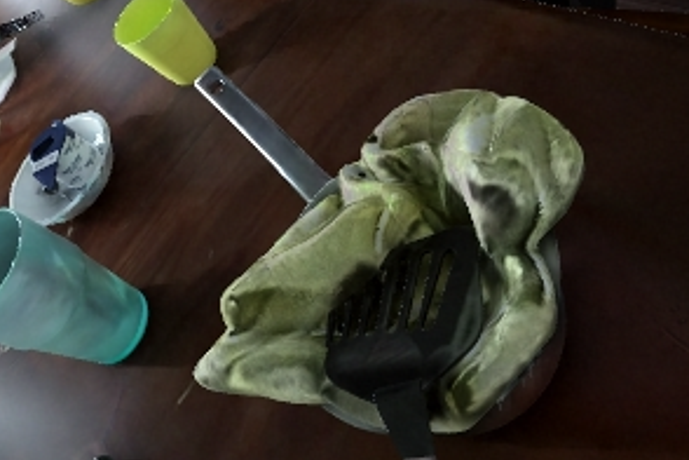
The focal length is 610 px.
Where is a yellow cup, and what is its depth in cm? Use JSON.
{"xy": [144, 17], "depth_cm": 63.0}
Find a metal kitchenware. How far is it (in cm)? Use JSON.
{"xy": [233, 104], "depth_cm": 43.2}
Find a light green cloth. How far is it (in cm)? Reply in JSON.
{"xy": [437, 170], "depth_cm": 32.9}
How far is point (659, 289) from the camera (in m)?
0.32
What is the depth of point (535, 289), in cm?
25.9
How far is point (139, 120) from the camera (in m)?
0.65
